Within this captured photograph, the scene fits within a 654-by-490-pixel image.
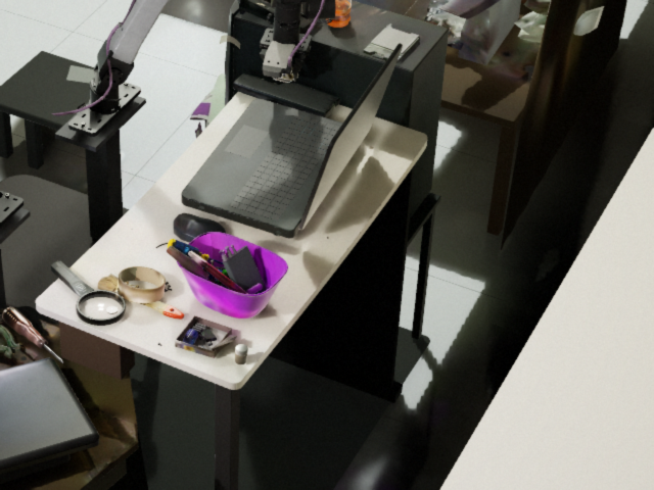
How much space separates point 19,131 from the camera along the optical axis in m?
4.91

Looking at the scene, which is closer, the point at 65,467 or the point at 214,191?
the point at 65,467

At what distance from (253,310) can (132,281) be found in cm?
26.3

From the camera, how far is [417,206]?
394.3 centimetres

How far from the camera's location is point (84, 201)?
13.027 ft

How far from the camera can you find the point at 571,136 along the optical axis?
16.475ft

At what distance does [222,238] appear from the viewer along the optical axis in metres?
3.23

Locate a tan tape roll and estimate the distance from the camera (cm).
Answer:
[156,279], 322.0 cm

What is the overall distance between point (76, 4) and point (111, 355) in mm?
2561

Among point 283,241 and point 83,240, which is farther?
point 83,240

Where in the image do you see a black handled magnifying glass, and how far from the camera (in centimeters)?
[106,306], 314.7 centimeters

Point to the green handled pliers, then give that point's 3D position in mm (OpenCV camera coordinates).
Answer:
(20, 357), at (-590, 218, 3206)

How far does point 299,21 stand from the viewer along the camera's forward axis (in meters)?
3.56

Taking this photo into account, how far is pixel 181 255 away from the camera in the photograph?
10.285ft

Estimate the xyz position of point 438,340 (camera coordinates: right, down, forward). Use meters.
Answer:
(0.289, 0.247, 4.295)

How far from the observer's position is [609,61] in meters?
5.35

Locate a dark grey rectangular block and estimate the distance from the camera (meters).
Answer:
(243, 274), 3.172 meters

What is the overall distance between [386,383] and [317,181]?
3.300ft

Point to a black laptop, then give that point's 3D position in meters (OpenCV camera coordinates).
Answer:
[300, 159], at (-0.055, -0.180, 3.508)

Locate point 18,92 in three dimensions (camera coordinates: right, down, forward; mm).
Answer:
(-871, -432, 4698)

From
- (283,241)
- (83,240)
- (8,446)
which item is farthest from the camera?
(83,240)

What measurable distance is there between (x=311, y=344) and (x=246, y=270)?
993 millimetres
